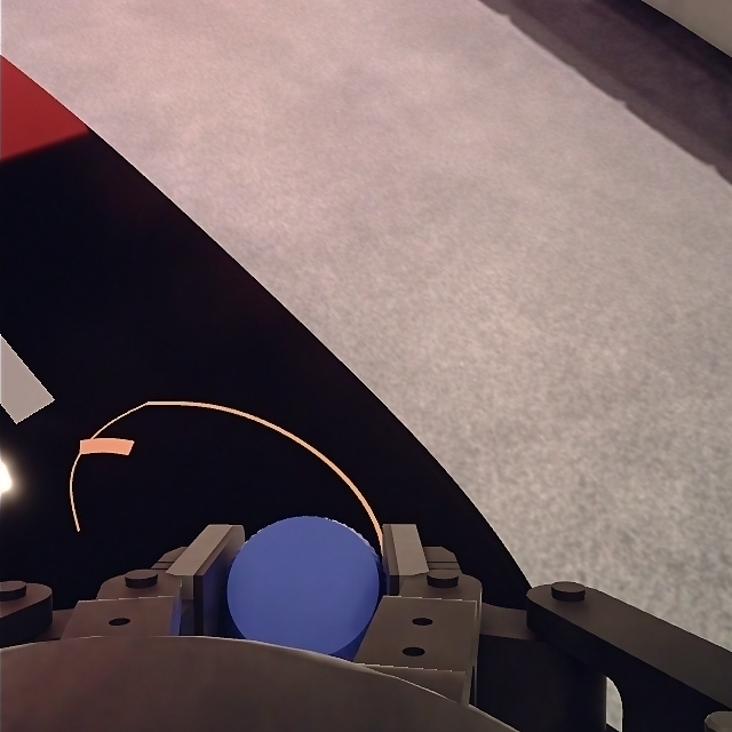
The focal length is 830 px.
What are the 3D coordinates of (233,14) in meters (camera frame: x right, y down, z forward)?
(-0.231, -0.614, 1.452)

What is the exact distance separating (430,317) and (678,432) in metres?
0.311

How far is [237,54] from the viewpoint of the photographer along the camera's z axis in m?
1.373

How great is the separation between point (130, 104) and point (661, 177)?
2.624 ft

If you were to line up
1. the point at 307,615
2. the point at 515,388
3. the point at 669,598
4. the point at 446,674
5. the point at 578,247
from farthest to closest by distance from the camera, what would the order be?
1. the point at 578,247
2. the point at 515,388
3. the point at 669,598
4. the point at 307,615
5. the point at 446,674

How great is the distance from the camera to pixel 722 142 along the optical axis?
4.001 feet

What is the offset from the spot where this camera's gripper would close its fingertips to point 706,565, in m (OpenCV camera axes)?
(0.341, 0.150, 0.638)

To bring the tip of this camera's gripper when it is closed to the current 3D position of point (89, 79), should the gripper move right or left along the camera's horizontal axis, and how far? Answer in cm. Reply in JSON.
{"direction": "left", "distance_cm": 43.0}

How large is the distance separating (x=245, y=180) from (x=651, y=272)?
56.3 centimetres

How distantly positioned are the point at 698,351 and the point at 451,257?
32.0cm

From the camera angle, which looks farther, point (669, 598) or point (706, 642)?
point (669, 598)

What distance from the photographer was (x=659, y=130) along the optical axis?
1.237 meters

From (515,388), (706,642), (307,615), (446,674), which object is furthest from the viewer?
(515,388)

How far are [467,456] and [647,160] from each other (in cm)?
58.1

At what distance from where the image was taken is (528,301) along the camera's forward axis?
102.4 centimetres

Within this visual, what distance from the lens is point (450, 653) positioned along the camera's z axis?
9.0 centimetres

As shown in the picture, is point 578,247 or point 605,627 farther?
point 578,247

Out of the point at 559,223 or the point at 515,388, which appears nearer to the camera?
the point at 515,388

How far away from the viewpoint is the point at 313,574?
0.490 feet

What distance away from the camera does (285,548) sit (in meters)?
0.152

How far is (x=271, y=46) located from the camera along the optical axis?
1387 mm

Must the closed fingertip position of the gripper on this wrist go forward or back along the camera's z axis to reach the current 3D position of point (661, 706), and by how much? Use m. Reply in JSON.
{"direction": "back", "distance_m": 0.070}

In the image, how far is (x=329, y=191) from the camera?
1155 mm

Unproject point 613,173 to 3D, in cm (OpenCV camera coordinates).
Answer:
(35.0, -27.3, 117.6)

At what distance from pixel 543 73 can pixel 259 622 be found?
1.330 m

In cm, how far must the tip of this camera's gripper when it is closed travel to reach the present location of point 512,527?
69.3

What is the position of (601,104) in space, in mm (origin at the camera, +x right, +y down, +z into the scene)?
(361, -402, 1280)
